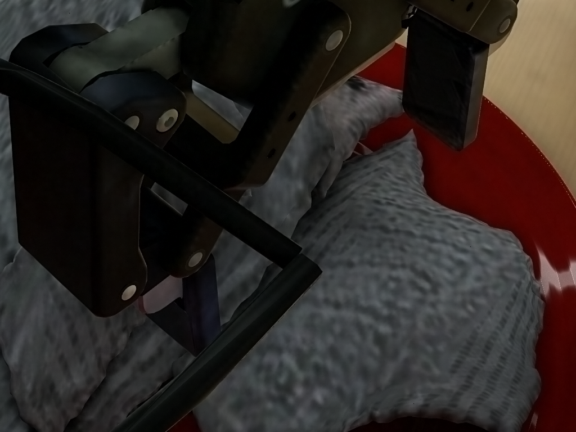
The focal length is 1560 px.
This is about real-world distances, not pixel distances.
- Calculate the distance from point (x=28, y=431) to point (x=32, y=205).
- Approximately 10.0 cm.
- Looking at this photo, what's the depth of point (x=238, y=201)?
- 33.2 cm or so.
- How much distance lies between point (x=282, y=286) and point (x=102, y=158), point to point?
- Roughly 4.7 cm in a straight line.
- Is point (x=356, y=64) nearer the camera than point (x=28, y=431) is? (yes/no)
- yes
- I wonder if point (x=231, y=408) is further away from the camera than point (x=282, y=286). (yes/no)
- yes
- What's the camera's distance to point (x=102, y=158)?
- Estimated at 28.6 cm.
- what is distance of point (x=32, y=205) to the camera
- I'd say 31.4 cm.
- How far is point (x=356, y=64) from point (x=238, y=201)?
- About 4.0 cm apart.
